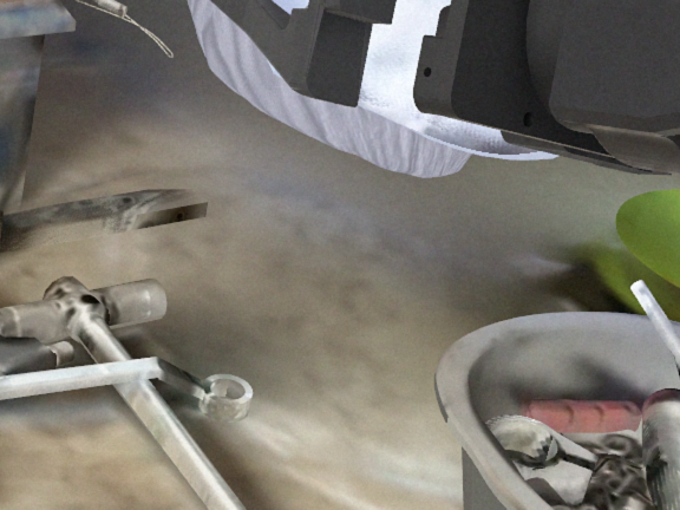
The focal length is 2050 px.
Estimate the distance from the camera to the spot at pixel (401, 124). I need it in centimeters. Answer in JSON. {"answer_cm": 106.9}
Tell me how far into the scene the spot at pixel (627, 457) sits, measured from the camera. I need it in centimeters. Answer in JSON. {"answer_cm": 85.3}
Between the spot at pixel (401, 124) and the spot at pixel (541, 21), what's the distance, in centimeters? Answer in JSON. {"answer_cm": 55.5}
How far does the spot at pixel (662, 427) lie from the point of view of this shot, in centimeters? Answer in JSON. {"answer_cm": 84.0}
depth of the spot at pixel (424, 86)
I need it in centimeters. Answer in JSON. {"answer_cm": 50.8}
